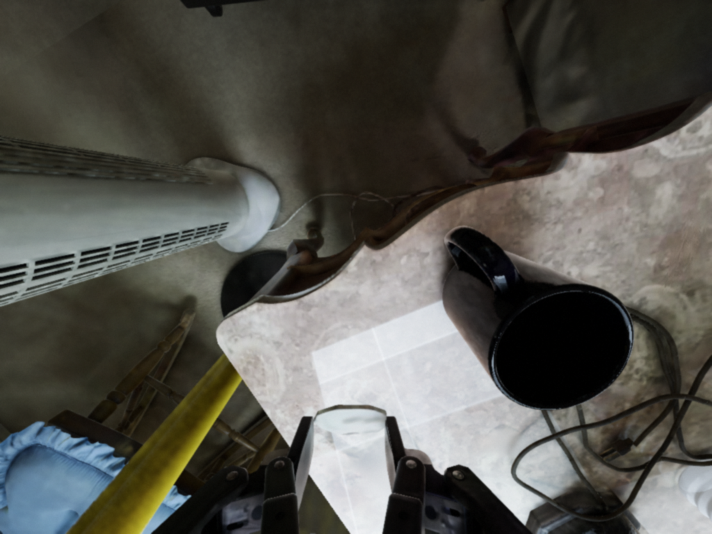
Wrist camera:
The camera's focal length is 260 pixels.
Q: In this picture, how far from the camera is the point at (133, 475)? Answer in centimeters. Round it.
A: Approx. 30 centimetres
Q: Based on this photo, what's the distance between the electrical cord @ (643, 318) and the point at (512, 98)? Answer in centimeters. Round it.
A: Approx. 67 centimetres
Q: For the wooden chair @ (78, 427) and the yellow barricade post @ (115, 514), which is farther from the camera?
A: The wooden chair
